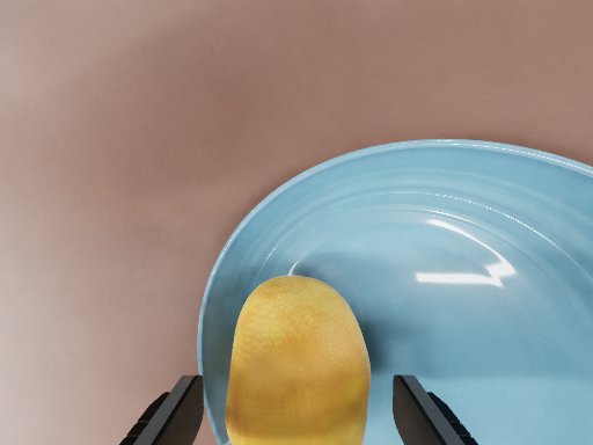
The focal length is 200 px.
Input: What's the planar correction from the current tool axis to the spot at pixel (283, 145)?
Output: left by 9 mm / up by 116 mm
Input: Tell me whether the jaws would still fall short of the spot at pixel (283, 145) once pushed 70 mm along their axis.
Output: no
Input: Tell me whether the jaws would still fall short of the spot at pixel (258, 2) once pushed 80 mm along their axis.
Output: no
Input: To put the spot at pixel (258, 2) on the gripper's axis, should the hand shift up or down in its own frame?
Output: up
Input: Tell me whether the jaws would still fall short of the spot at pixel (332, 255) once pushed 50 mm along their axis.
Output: no
